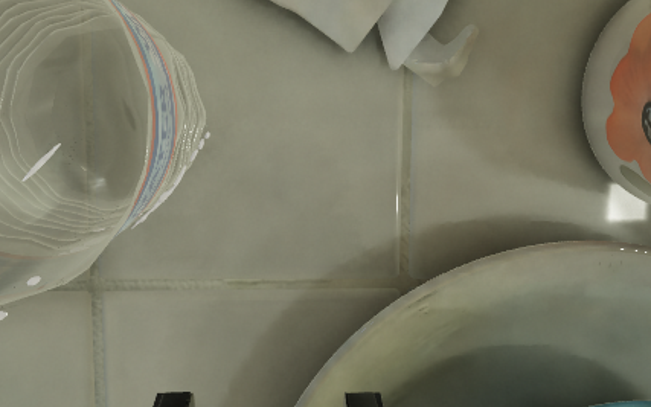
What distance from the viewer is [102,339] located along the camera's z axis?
0.878 feet

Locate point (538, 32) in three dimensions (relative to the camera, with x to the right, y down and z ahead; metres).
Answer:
(0.075, -0.060, 0.269)

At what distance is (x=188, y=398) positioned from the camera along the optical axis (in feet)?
0.478

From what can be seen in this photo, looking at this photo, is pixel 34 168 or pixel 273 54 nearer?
pixel 34 168

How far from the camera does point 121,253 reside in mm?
264

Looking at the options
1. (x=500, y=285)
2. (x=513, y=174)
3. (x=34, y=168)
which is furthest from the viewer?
(x=513, y=174)

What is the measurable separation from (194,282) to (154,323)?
0.021 m

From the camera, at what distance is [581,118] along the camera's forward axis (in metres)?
0.274

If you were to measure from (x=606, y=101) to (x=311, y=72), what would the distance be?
0.321 feet

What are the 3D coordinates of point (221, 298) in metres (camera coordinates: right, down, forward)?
(-0.037, 0.034, 0.270)

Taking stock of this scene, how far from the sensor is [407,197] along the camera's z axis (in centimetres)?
27.2

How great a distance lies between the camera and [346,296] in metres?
0.274

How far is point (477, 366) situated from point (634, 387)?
60mm

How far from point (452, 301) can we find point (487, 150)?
0.058 metres

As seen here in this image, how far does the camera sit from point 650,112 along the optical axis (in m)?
0.225

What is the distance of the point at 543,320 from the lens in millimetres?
270

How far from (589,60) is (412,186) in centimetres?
7.5

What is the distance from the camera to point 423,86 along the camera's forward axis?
0.267 metres

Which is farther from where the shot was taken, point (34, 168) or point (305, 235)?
point (305, 235)

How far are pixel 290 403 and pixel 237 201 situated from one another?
0.077 meters

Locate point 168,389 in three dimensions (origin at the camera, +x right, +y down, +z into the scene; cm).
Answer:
(-5.7, 6.8, 27.2)

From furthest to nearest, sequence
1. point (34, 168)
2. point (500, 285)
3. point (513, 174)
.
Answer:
point (513, 174) → point (500, 285) → point (34, 168)
